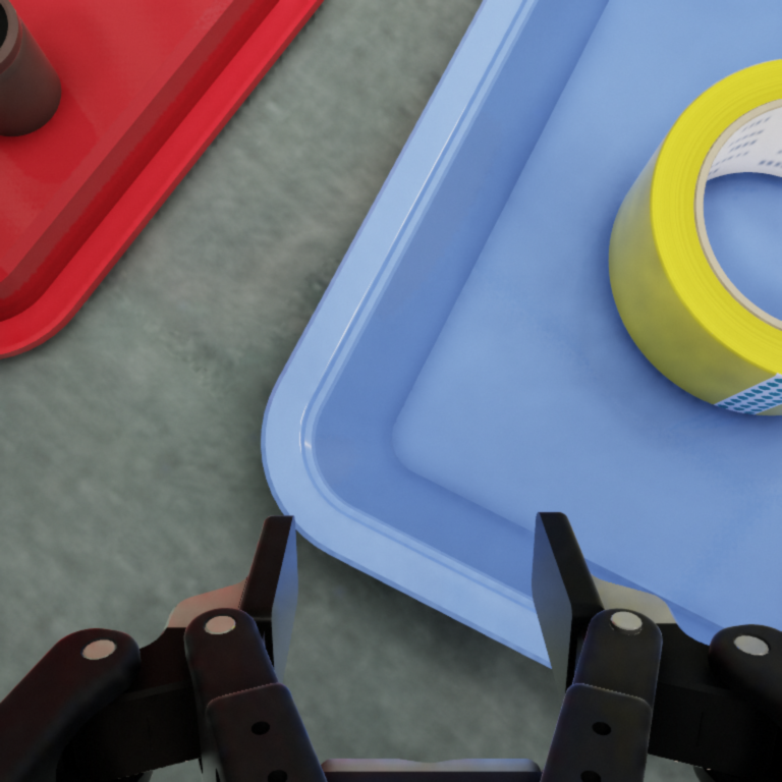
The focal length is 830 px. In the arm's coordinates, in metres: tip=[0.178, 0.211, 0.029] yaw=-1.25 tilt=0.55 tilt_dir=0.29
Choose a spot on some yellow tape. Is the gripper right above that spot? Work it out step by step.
Yellow tape: pixel (656, 285)
Where the gripper would land: (404, 547)
Gap right in the image ≈ 0.080 m
Gap up in the image ≈ 0.082 m
Image right, in the arm's axes = (cos(yaw), sin(yaw)) = (cos(-1.25), sin(-1.25)) = (0.315, -0.949)
Image up, in the arm's axes = (-sin(yaw), cos(yaw)) = (0.949, 0.315)
Move = gap right × image right + gap up × image up = 0.080 × (0.315, -0.949) + 0.082 × (0.949, 0.315) = (0.103, -0.050) m
New position = tip + move = (0.178, 0.211) + (0.103, -0.050) = (0.281, 0.161) m
Length of the move = √(0.103² + (-0.050)²) = 0.114 m
Lined up (within 0.02 m)? 0.114 ≥ 0.02, so no
